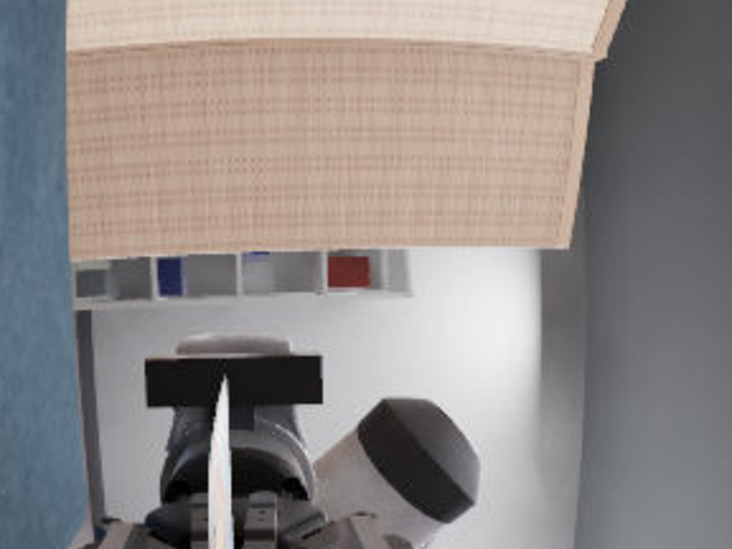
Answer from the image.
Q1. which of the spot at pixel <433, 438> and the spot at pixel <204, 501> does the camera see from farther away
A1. the spot at pixel <433, 438>

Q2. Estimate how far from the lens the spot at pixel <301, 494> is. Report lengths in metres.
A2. 0.326 m

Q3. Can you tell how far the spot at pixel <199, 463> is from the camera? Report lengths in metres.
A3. 0.316 m

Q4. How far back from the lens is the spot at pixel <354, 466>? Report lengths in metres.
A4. 0.445 m

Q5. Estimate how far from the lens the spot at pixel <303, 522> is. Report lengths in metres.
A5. 0.288 m

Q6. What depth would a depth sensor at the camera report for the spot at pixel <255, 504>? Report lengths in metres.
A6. 0.286 m

